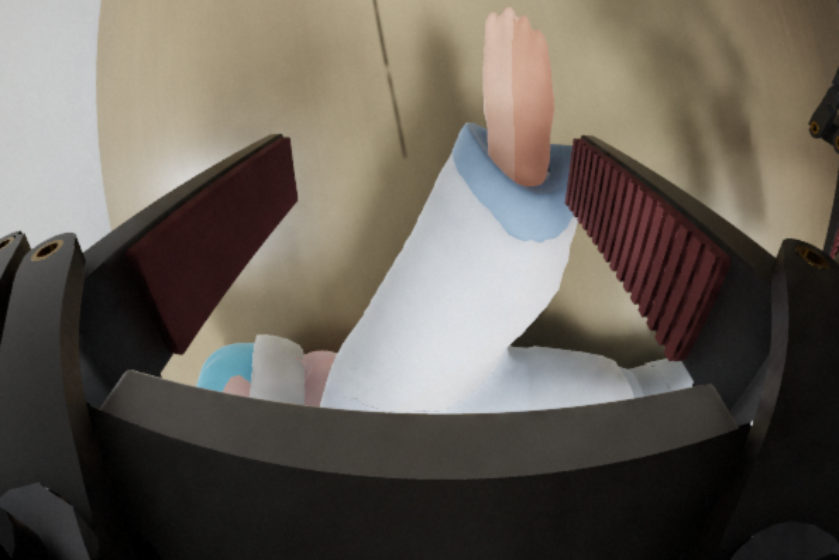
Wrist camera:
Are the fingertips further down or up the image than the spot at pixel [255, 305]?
up
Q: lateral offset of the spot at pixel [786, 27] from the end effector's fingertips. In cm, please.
23.4 right
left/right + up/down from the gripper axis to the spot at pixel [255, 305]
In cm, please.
15.1 left / 15.2 down
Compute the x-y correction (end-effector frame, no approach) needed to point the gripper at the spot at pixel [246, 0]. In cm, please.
15.5 left / 9.1 up
